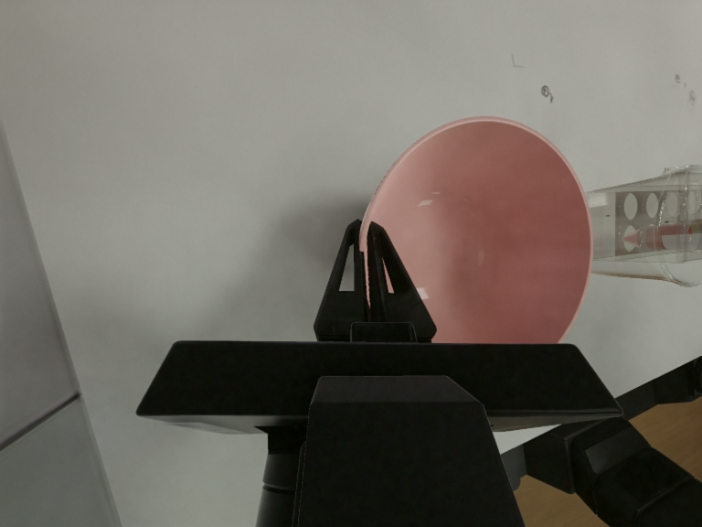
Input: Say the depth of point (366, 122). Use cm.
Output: Around 19.2 centimetres
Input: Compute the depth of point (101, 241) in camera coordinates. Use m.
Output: Around 0.152 metres
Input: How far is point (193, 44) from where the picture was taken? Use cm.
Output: Around 15.9 centimetres
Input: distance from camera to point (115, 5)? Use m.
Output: Around 0.147 metres
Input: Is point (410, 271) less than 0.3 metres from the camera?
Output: Yep
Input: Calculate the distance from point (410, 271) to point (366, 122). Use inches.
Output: Around 5.5 inches
